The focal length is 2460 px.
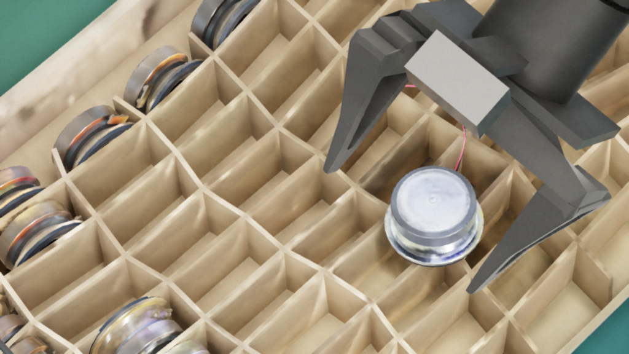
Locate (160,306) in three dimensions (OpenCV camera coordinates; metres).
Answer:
(-0.082, 0.069, 1.304)

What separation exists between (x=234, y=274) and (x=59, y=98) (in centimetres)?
15.0

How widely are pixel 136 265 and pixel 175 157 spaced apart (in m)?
0.071

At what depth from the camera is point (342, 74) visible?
54.47 inches

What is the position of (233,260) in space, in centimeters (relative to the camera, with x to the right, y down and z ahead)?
(-4.4, 4.5, 134.4)

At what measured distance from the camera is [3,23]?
144.6 cm

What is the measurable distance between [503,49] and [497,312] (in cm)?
21.9

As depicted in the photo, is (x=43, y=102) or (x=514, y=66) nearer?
(x=514, y=66)

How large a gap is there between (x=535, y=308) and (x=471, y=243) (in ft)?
0.171

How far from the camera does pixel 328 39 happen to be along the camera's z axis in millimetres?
1374

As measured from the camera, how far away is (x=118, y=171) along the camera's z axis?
1.369 meters

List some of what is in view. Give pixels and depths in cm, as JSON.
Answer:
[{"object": "speaker driver", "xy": [431, 211], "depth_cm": 128.5}]

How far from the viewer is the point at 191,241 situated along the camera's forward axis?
135.8 cm

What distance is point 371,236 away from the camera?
131.4cm

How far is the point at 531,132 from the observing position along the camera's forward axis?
44.80 inches

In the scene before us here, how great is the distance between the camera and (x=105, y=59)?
1.414 meters

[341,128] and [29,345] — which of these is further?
[29,345]

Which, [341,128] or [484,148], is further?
[484,148]
